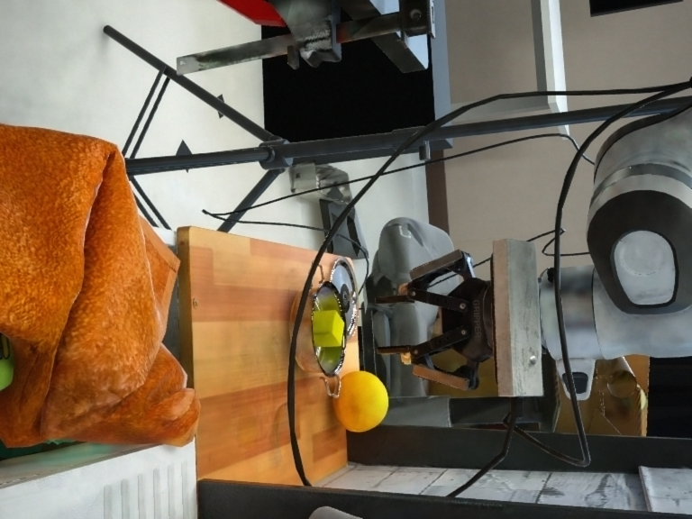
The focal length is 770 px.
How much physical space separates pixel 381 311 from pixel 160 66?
23.70 inches

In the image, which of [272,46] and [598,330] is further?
[272,46]

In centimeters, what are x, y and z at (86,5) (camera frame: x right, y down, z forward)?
(-48.2, -47.0, 142.8)

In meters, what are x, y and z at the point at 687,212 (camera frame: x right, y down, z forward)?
(0.261, -0.036, 0.591)

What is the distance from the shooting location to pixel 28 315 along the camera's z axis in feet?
1.364

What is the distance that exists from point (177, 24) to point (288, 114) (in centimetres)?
44.9

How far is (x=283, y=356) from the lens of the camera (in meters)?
0.759

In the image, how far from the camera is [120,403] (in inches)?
19.17

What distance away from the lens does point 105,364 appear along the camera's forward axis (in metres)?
0.454

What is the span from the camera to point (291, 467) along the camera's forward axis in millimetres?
758

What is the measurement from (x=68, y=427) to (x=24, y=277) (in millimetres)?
108

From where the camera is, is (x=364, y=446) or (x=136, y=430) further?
(x=364, y=446)

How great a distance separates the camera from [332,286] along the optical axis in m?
0.821

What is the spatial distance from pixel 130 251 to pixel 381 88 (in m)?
1.627

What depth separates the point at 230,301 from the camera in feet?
2.181

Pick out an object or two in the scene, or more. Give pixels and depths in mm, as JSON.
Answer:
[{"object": "light stand", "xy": [278, 159], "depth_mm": 1199}, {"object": "yellow ball", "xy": [361, 394], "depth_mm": 846}]

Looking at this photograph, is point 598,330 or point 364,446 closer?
point 598,330

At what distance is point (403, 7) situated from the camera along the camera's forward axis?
67.9 centimetres
